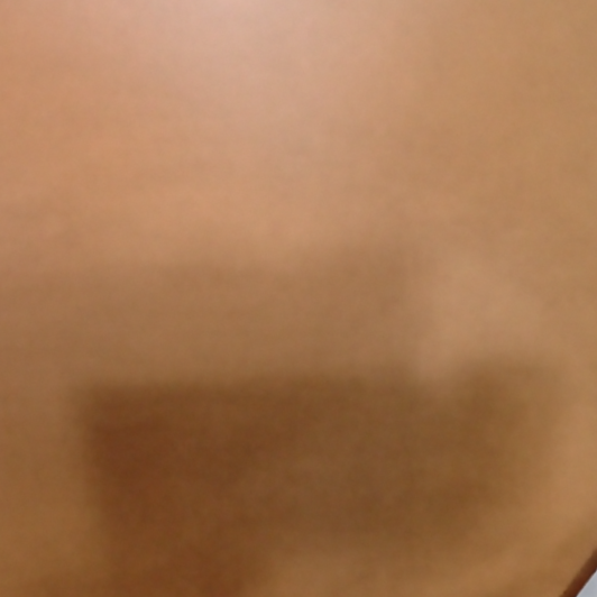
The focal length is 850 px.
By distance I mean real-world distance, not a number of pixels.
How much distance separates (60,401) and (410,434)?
0.263 feet

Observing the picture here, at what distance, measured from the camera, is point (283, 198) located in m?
0.17

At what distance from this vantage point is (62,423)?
0.18 meters

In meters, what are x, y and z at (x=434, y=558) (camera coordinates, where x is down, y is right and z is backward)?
(0.068, 0.036, -0.221)

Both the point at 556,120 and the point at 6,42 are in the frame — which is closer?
the point at 6,42

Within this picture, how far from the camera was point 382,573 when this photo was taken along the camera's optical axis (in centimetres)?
22.0

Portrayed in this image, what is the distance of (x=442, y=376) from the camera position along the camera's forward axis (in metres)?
0.19

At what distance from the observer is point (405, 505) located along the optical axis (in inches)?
8.29

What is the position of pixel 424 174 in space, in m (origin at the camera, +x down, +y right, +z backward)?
(-0.025, 0.026, -0.171)

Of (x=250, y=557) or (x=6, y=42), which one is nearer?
(x=6, y=42)

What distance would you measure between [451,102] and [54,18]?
74 millimetres

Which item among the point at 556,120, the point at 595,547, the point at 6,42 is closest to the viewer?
the point at 6,42

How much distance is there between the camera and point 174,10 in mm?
150

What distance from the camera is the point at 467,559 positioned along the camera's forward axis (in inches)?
8.77

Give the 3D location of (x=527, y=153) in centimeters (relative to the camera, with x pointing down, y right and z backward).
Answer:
(-3.0, 4.7, -17.2)

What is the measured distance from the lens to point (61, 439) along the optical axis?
0.19 meters

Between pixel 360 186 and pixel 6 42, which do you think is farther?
pixel 360 186

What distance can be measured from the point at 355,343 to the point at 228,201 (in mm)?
44

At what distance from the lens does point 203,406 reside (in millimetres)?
188

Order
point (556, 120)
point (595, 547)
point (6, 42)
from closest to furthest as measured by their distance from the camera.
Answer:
point (6, 42) < point (556, 120) < point (595, 547)

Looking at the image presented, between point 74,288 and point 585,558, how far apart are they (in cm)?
15.5

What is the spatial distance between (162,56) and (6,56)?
0.087 feet

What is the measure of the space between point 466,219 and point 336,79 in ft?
0.14
